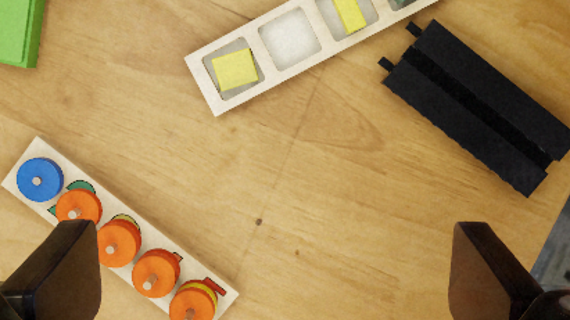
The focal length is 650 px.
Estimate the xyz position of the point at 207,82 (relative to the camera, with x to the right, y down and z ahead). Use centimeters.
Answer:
(-6.2, -6.2, 51.9)

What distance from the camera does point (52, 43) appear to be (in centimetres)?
53.3

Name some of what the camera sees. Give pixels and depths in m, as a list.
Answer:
- green toy brick (21, 31): 0.508 m
- orange ring (160, 269): 0.522 m
- yellow block (355, 20): 0.493 m
- black slab (494, 126): 0.526 m
- blue ring (47, 184): 0.526 m

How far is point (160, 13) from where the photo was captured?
0.527 meters

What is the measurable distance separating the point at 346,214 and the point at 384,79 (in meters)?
0.117

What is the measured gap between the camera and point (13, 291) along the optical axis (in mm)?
109

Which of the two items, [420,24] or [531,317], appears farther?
[420,24]

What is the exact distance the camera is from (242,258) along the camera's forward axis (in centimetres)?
55.2

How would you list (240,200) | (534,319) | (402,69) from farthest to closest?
(240,200) → (402,69) → (534,319)

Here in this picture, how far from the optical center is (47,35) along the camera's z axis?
20.95 inches

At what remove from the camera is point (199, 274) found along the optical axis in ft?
1.780

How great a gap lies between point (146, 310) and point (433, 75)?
315mm

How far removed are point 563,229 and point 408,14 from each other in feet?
3.534

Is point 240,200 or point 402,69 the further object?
point 240,200

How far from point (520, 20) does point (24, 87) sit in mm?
409

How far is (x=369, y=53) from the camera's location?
0.526m

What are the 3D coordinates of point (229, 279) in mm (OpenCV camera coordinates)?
(-48, 103, 555)

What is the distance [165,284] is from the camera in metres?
0.524
